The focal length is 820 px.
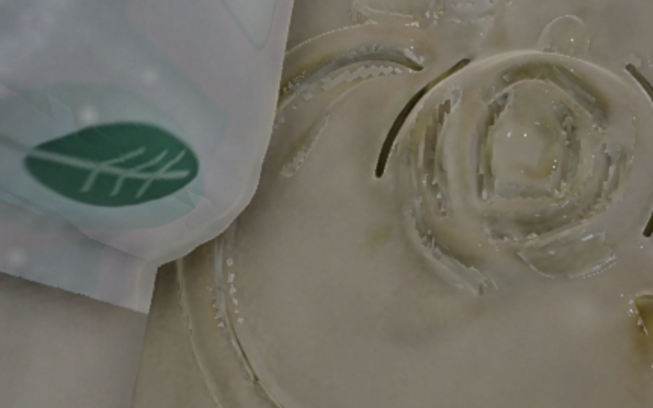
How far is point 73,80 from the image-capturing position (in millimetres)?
125

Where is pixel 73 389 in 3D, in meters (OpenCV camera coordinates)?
(-0.062, 0.045, 0.195)

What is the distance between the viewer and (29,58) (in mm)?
116

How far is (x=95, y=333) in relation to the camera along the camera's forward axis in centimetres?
20.3

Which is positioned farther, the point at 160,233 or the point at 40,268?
the point at 160,233

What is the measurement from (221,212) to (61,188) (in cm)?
5.0

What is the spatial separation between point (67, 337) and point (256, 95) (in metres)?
0.07

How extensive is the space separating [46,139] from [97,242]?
5.0 centimetres

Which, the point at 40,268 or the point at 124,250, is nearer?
the point at 40,268

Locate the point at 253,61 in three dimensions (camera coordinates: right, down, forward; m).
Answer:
(-0.017, -0.032, 0.184)

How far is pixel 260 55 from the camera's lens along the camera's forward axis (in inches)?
7.40

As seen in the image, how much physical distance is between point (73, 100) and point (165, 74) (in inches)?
0.91

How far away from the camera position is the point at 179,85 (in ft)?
0.50

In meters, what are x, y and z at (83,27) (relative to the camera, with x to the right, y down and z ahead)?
(-0.037, -0.027, 0.122)

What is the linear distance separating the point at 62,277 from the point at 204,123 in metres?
0.04

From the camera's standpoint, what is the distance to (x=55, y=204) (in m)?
0.15

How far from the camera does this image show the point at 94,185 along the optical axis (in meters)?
0.15

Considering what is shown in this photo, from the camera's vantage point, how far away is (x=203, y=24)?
0.518 ft

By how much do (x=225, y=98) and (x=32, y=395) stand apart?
80 millimetres

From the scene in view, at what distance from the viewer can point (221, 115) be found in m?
0.17
